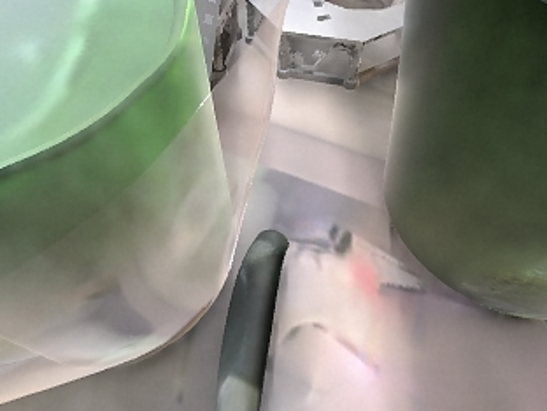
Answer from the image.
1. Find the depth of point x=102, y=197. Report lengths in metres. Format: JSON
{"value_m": 0.073}
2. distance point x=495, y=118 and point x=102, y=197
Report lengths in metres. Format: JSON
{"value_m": 0.090}
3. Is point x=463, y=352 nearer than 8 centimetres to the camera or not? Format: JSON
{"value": false}
